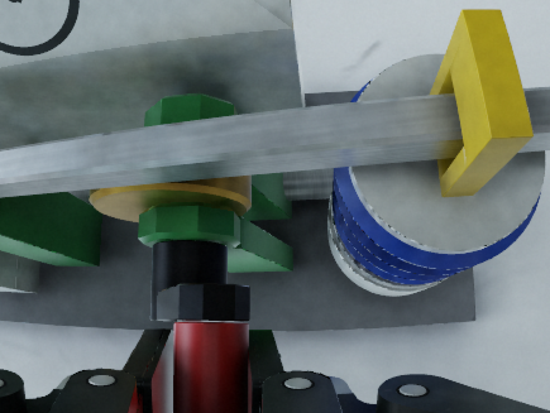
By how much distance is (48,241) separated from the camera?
17.4cm

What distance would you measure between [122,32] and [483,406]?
0.120 metres

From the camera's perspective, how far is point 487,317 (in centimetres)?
20.7

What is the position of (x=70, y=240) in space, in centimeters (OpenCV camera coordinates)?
(-8.4, 1.5, 19.1)

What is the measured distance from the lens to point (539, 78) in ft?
0.756

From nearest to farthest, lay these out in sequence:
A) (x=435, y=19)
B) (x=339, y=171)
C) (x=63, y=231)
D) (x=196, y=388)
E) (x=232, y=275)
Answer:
(x=196, y=388)
(x=339, y=171)
(x=63, y=231)
(x=232, y=275)
(x=435, y=19)

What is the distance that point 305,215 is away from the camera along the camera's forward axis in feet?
0.706

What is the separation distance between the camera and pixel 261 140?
0.330 feet

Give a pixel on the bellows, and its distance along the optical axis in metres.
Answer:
(395,244), 0.115 metres

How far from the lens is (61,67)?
0.134 m

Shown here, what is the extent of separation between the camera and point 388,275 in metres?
0.158

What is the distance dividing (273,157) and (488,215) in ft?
0.168

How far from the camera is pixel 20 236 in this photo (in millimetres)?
155

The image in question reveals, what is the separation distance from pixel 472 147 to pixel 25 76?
12.8 cm

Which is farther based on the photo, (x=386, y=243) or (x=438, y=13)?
(x=438, y=13)

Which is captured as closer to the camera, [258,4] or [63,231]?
[258,4]

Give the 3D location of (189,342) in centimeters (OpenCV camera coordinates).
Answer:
(-1.8, 2.9, 10.2)

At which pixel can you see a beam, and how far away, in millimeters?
(183,147), 104 millimeters

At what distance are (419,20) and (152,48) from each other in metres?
0.169
